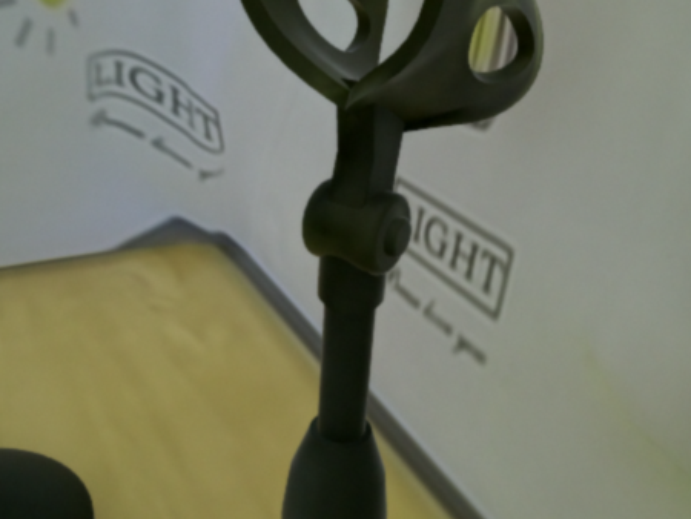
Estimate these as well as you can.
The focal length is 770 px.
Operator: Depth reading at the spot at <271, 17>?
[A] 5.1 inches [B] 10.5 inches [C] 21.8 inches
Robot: A
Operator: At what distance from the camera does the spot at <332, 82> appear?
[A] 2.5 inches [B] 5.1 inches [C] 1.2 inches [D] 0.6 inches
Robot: B
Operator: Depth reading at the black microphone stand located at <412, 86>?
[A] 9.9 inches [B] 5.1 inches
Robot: B
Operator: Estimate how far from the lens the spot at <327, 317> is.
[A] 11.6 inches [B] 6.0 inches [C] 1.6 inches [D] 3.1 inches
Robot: B
